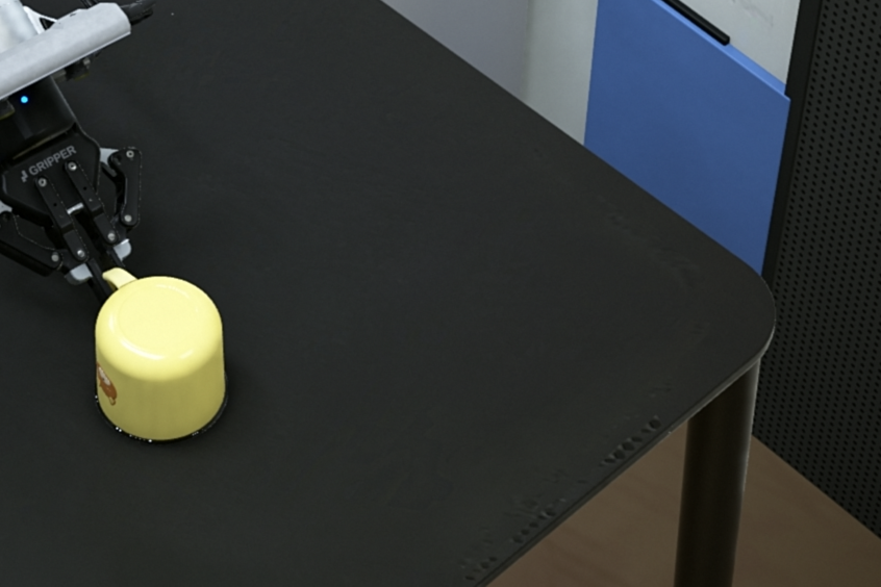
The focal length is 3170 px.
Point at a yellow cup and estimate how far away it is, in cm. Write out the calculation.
Location: (159, 339)
Endpoints: (159, 444), (164, 276)
Size in the image = √((164 − 159)² + (444 − 276)²) = 168 px
Actual size ≈ 11.8 cm
Depth = focal length × actual size ÷ size in the image = 3170 × 11.8 ÷ 168 = 222.7 cm
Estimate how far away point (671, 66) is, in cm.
294.4
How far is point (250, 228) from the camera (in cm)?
235.7
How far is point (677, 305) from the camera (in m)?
2.305
